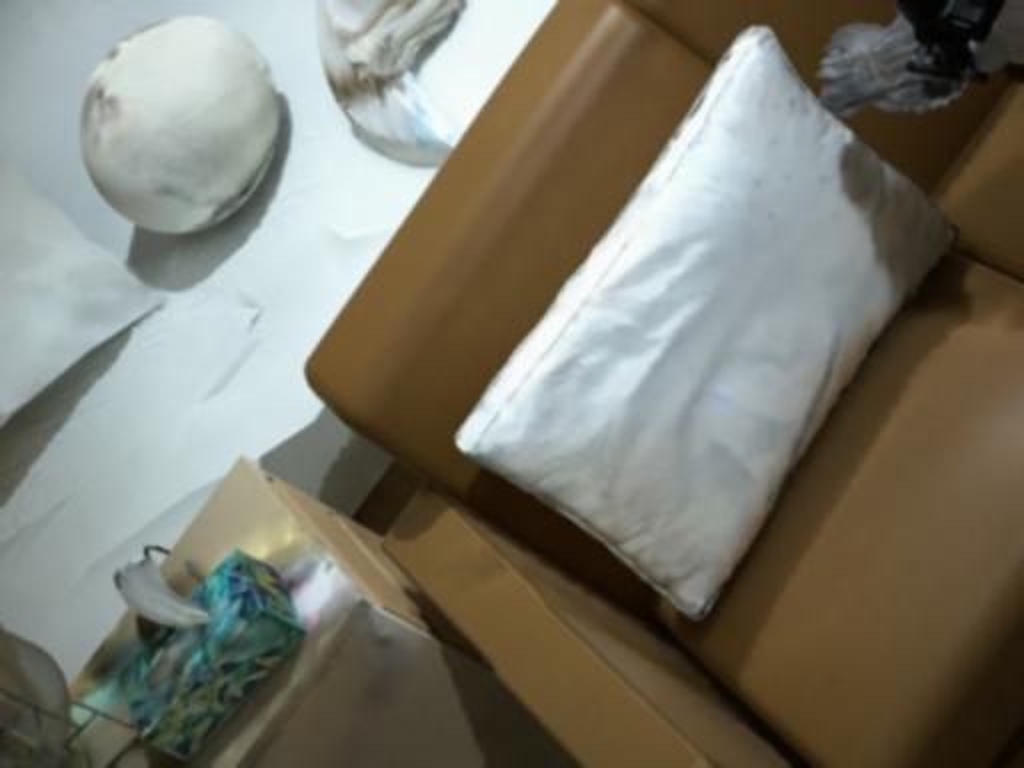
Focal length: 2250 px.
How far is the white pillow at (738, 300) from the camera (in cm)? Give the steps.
Real span ≈ 53.4 cm
Endpoints: (579, 525), (856, 136)
Span in the image = √((856 − 579)² + (525 − 136)²) = 478 px
Depth = focal length × real span ÷ span in the image = 2250 × 53.4 ÷ 478 = 251.4 cm
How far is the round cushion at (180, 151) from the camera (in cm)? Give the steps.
Real span ≈ 30.9 cm
Endpoints: (180, 16), (180, 231)
Span in the image = 231 − 16 = 215 px
Depth = focal length × real span ÷ span in the image = 2250 × 30.9 ÷ 215 = 323.4 cm
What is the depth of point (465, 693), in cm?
274.6
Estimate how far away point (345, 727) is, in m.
2.68
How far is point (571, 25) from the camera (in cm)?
262.9
